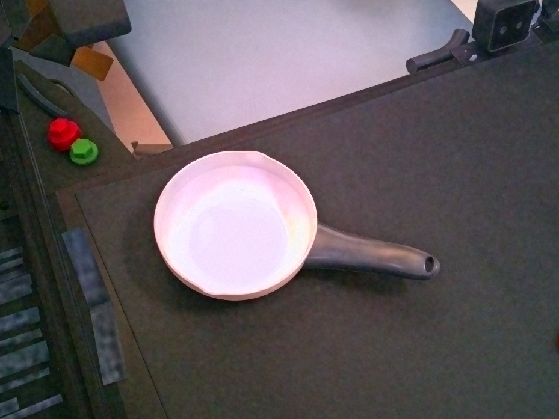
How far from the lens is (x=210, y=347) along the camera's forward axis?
43.7 centimetres

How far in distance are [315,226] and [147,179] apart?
0.148 metres

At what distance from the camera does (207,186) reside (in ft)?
1.612

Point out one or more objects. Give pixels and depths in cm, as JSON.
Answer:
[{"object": "red toy nut", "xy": [59, 134], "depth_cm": 64.0}, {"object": "dark grey curved bar", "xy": [37, 98], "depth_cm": 68.3}, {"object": "green toy nut", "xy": [85, 152], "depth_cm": 63.9}, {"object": "white pan", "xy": [240, 197], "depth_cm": 49.5}]

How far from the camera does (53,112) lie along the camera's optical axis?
67.6 centimetres

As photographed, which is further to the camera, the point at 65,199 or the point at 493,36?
the point at 493,36

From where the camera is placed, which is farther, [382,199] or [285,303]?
[382,199]

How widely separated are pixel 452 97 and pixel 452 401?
0.266 metres

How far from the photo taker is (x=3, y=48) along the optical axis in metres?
0.547

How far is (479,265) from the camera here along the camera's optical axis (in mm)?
469

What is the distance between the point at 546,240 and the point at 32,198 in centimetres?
39.4

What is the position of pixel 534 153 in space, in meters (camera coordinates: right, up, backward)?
(0.213, 0.047, -0.520)

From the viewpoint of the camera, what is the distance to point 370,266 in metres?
0.434

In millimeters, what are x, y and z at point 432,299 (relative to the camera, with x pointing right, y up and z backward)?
(112, -66, -455)

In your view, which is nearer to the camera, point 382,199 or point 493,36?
point 382,199

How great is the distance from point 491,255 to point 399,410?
14.0 centimetres

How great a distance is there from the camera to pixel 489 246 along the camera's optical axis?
477 millimetres

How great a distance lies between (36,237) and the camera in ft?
1.529
